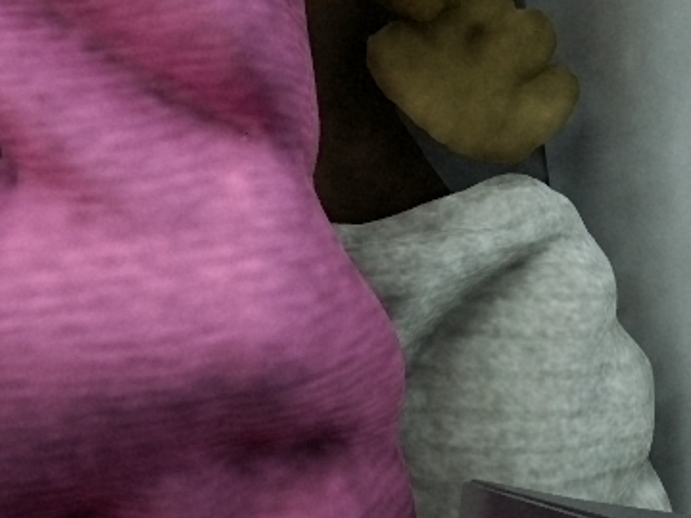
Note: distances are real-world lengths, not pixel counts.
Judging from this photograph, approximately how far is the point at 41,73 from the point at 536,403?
11.0 cm

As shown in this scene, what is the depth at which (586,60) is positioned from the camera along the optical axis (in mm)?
194

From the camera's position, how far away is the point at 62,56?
99mm

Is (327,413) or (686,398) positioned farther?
(686,398)

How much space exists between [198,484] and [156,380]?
2.0cm

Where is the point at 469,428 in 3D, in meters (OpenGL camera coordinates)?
(0.025, -0.035, -0.154)

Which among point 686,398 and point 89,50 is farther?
point 686,398

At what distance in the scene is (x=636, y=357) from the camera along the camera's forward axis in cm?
16.0

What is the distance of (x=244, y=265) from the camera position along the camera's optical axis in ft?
0.288

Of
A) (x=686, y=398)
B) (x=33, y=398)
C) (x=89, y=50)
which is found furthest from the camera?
(x=686, y=398)

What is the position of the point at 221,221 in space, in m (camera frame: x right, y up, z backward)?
(-0.015, 0.005, -0.090)

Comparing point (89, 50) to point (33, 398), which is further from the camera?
point (89, 50)

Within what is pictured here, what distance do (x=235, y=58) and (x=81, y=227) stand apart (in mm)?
29

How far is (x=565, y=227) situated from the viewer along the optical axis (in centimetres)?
15.5

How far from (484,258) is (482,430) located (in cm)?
3.6

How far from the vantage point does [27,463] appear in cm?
8.7

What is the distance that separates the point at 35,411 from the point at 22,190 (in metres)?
0.031

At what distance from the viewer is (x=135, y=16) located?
0.096 m

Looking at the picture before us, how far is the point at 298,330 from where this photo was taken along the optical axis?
0.287 ft

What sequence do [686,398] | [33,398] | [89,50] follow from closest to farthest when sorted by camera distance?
1. [33,398]
2. [89,50]
3. [686,398]

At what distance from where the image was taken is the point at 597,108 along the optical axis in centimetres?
19.1

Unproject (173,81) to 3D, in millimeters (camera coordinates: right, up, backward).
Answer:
(-24, 24, -100)

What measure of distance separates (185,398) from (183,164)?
0.098 feet
